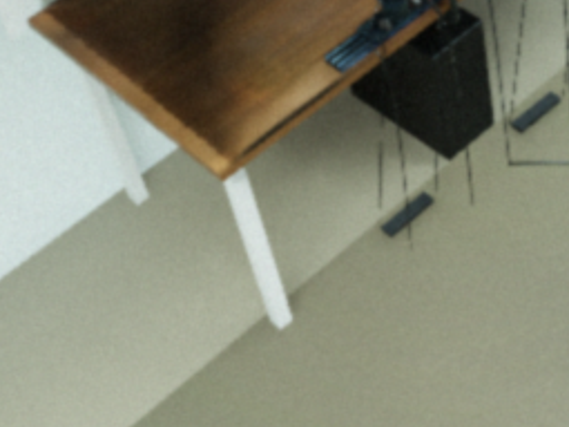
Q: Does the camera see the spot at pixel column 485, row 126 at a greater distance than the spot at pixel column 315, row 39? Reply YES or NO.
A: YES.
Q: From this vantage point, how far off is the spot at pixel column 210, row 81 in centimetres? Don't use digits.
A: Three hundred thirty-eight centimetres.
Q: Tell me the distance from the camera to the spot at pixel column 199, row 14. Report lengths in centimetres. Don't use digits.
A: Three hundred fifty-four centimetres.
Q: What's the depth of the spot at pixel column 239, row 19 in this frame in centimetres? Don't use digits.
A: Three hundred fifty centimetres.
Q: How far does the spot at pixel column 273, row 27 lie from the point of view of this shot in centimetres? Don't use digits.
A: Three hundred forty-six centimetres.
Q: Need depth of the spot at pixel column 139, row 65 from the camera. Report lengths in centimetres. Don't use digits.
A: Three hundred forty-seven centimetres.
